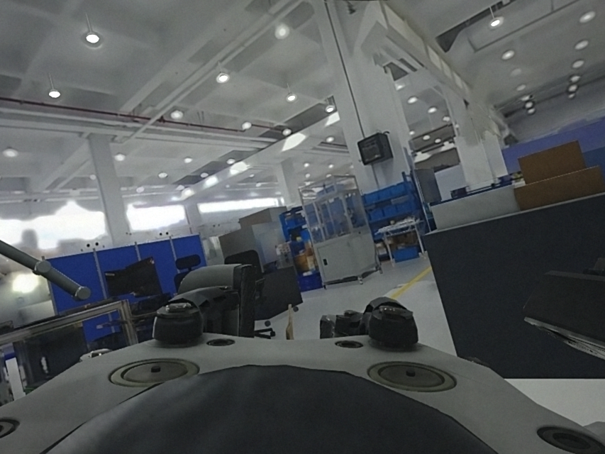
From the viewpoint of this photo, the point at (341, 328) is 100 millimetres away.
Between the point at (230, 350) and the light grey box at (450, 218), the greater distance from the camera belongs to the light grey box at (450, 218).
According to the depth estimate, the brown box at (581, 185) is 1035 millimetres from the camera.
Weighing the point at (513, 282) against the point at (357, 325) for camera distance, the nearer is the point at (357, 325).
